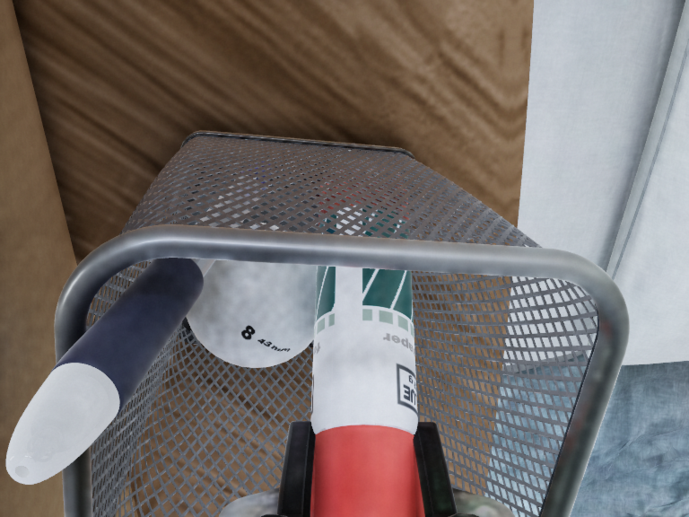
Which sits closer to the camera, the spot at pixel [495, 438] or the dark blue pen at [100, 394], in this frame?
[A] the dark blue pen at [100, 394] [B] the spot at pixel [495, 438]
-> [A] the dark blue pen at [100, 394]
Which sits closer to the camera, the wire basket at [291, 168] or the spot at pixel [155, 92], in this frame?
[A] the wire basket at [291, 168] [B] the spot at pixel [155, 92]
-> [A] the wire basket at [291, 168]
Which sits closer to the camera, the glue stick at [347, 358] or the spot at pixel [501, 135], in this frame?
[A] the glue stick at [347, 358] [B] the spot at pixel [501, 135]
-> [A] the glue stick at [347, 358]
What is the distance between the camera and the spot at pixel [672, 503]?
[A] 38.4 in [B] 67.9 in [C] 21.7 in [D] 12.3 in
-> [A] 38.4 in
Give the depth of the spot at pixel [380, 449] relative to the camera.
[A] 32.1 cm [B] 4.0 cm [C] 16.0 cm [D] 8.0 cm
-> [C] 16.0 cm
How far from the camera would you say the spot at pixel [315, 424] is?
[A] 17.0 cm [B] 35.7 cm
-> [A] 17.0 cm
